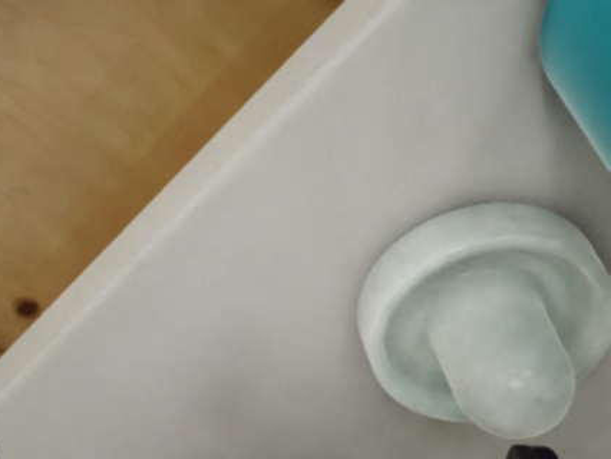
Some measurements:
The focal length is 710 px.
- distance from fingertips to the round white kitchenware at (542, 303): 19.5 centimeters
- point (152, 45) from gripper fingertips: 31.1 centimeters
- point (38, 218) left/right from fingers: left by 13.6 centimeters
